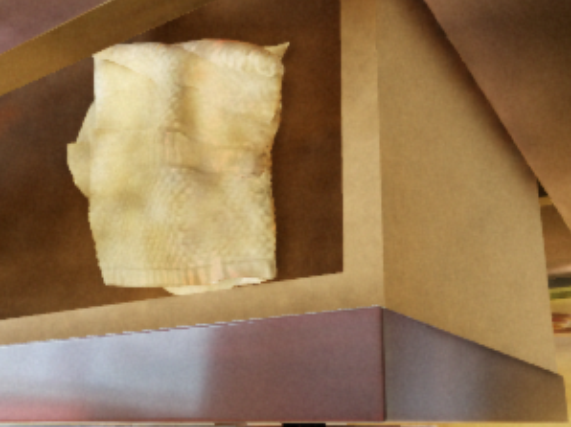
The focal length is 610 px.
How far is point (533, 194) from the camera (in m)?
0.263
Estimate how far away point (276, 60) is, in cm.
33.6
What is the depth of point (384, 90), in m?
0.123
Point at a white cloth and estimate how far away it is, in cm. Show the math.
Pixel: (188, 115)
Edge pixels: (166, 291), (181, 44)
Span in pixels = √((181 − 166)² + (291 − 44)²) = 247 px
Physical span ≈ 13.9 cm
Depth = focal length × physical span / span in pixels = 610 × 13.9 / 247 = 34.3 cm
